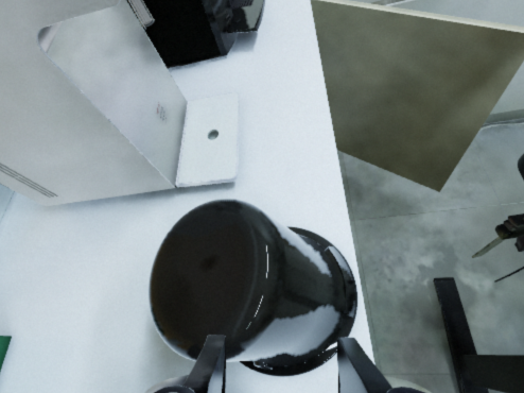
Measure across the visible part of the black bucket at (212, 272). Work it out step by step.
Physical size ≈ 21.5 cm
Opposite edges: (151, 267), (357, 307)
Size in pixels = √((357 − 151)² + (307 − 267)²) = 210 px
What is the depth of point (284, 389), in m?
0.294
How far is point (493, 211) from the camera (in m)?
1.140
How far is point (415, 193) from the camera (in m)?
1.246
